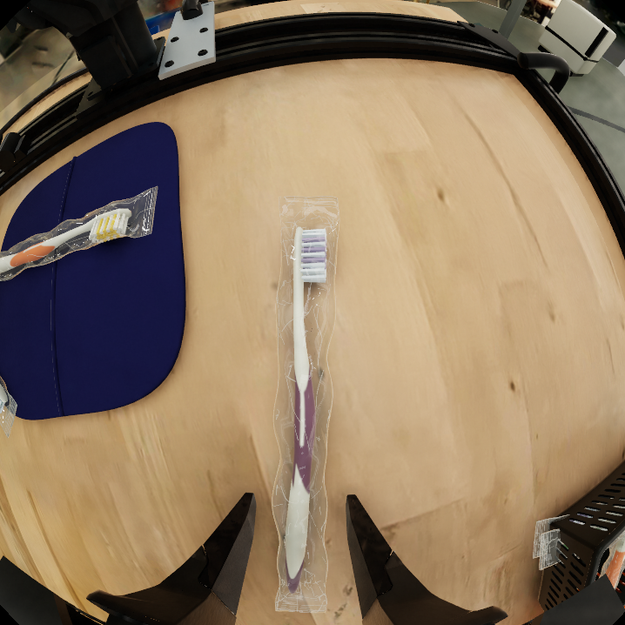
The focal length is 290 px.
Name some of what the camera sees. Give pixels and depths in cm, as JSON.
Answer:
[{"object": "orange toothbrush", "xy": [52, 245], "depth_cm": 12.7}]

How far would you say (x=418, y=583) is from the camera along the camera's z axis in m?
0.056

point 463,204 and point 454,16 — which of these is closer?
point 463,204

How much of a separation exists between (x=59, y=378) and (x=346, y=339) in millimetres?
168

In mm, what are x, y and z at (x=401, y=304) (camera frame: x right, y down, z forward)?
(43, -4, 137)

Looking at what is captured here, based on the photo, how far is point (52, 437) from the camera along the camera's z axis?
0.401 feet

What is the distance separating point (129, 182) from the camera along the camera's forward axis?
0.151 meters

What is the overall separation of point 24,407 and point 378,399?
224 mm

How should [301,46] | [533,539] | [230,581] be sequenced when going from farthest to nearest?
[301,46] → [533,539] → [230,581]

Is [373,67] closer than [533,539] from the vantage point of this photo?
No

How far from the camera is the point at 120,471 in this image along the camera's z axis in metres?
0.120

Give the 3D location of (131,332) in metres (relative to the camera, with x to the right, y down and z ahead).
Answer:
(-0.093, 0.010, 0.131)

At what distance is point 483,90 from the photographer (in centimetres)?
17.4

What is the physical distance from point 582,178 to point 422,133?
162 millimetres

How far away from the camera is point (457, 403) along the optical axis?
127mm

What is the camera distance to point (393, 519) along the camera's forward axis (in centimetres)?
11.5

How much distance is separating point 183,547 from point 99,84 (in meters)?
0.306

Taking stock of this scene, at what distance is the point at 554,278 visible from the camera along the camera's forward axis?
0.456ft
